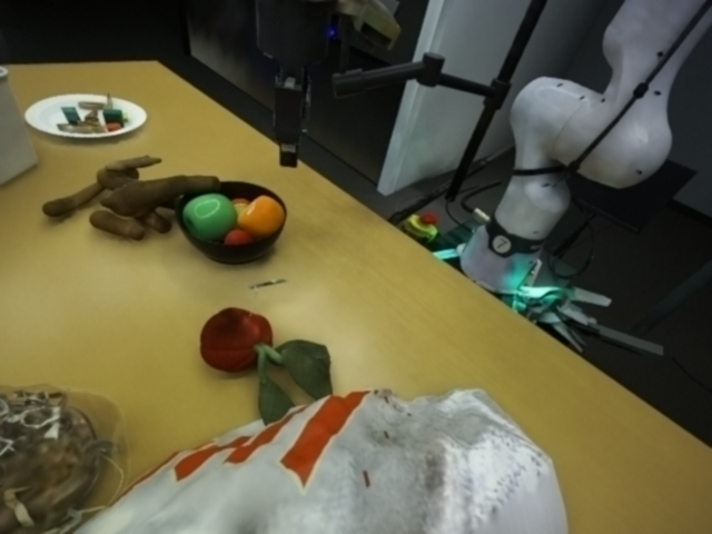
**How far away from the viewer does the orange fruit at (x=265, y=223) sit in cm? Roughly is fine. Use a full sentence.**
The z-distance from the camera to the orange fruit at (x=265, y=223) is 52 cm.

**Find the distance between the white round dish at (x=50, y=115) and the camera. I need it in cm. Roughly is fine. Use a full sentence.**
The camera sees the white round dish at (x=50, y=115) at a depth of 76 cm.

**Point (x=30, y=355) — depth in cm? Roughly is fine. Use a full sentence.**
The distance between the lens and point (x=30, y=355) is 40 cm.

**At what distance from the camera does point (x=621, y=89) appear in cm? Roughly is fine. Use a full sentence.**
The distance from the camera to point (x=621, y=89) is 48 cm.

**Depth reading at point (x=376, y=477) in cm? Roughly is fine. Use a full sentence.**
From the lens, point (x=376, y=477) is about 29 cm away.

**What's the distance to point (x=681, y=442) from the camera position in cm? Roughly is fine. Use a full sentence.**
Point (x=681, y=442) is at a depth of 49 cm.

